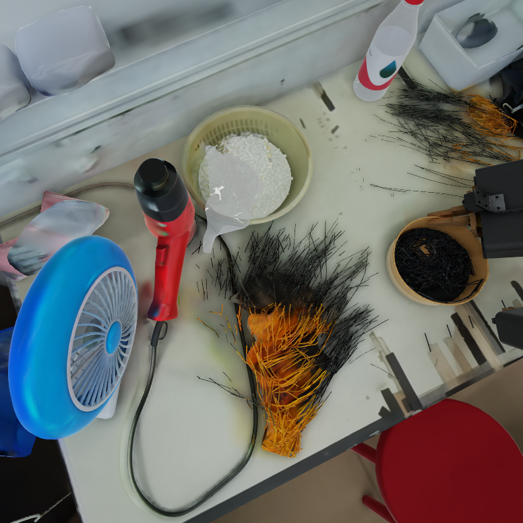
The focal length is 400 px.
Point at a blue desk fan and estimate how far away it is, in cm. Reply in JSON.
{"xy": [56, 344], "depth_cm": 41.6}
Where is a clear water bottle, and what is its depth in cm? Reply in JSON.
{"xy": [369, 88], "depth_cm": 72.5}
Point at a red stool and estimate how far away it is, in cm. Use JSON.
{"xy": [461, 497], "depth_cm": 82.3}
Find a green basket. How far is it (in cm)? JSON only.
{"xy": [212, 133], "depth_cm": 70.4}
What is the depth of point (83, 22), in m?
0.511
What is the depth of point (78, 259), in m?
0.455
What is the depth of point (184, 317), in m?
0.661
